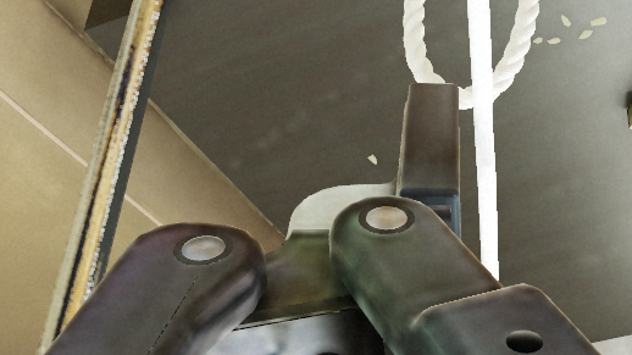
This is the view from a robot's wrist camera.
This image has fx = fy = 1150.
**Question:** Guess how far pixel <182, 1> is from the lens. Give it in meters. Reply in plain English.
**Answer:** The z-distance from the camera to pixel <182, 1> is 0.802 meters.

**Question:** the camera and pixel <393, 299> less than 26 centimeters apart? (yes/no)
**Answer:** Yes.

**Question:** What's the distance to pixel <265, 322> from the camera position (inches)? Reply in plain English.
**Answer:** Seen from the camera, pixel <265, 322> lies at a depth of 4.6 inches.

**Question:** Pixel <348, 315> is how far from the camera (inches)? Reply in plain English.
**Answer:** The z-distance from the camera to pixel <348, 315> is 4.6 inches.

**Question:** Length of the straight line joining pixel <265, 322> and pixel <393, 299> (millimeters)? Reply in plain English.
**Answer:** The direct distance between pixel <265, 322> and pixel <393, 299> works out to 15 millimeters.

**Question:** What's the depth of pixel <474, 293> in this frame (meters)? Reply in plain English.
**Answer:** The distance between the lens and pixel <474, 293> is 0.107 meters.

